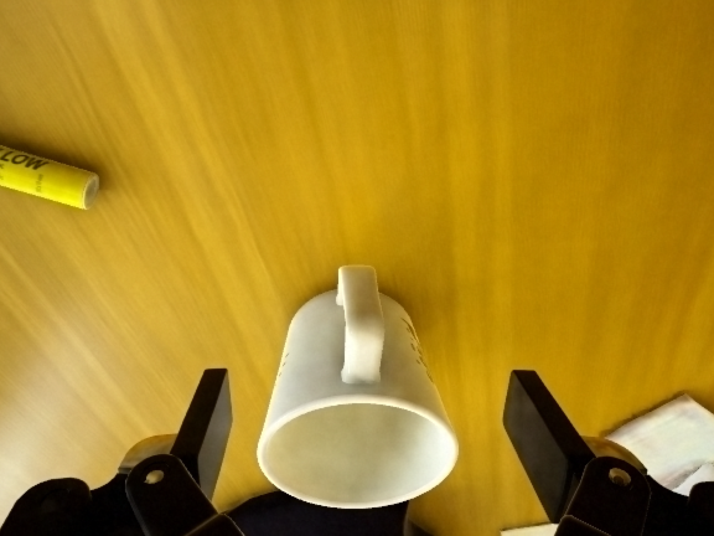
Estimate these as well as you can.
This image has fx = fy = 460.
(1) Between the white cup at (x=357, y=352) and the white folded paper at (x=661, y=446), which is nearer the lens?
A: the white folded paper B: the white cup
Solution: B
(2) Measure the straight-line distance from the white cup at (x=357, y=352) to the white folded paper at (x=661, y=446).
A: 127.5 cm B: 49.9 cm C: 79.8 cm D: 31.2 cm
Solution: D
(3) Compared with the spot at (x=68, y=84), is the spot at (x=485, y=372) farther from the camera?
A: Yes B: No
Solution: A
(4) Relative to the camera, is the spot at (x=73, y=60) farther off than the spot at (x=365, y=261)?
A: Yes B: No
Solution: B
(5) Taking the spot at (x=290, y=231) as the reference, how far behind it is the spot at (x=619, y=331) in depth?
A: 6.0 cm B: 12.1 cm
Solution: A
(6) How far does the spot at (x=705, y=469) lie from the point of view of this shot?
A: 38.4 cm B: 22.6 cm
Solution: A
